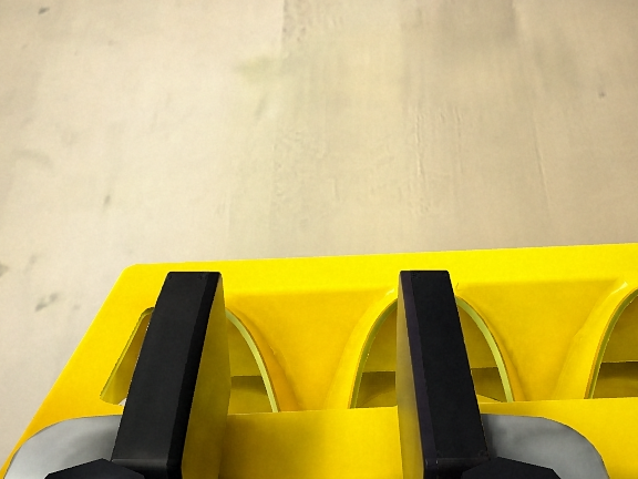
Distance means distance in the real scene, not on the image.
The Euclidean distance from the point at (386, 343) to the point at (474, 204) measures 90 millimeters.
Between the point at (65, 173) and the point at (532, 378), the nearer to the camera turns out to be the point at (532, 378).
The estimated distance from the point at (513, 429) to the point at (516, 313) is 79 millimeters.
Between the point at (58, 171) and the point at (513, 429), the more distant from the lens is the point at (58, 171).
